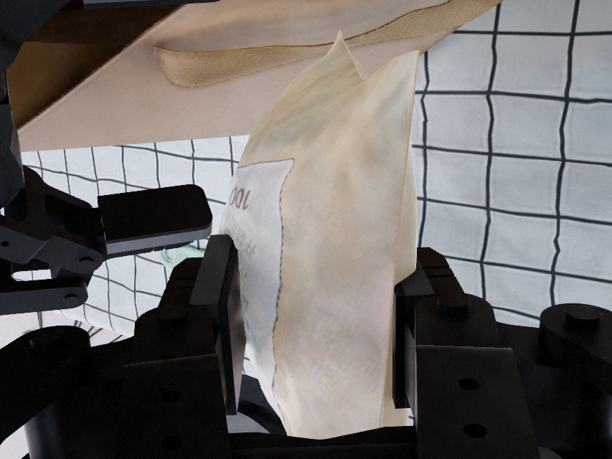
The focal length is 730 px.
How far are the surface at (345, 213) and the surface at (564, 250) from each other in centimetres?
Roughly 39.9 cm.
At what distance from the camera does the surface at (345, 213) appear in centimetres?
Around 12.1 cm.
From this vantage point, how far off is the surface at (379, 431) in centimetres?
9.0 cm from the camera.
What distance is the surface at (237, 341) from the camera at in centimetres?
Approximately 13.6 cm.
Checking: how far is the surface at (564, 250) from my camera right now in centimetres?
Close to 48.5 cm.
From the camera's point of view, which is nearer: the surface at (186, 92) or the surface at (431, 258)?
The closer one is the surface at (431, 258).
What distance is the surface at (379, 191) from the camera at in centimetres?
Depth: 11.4 cm.
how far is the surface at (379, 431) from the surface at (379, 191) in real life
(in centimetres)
I'd say 3.9 cm.
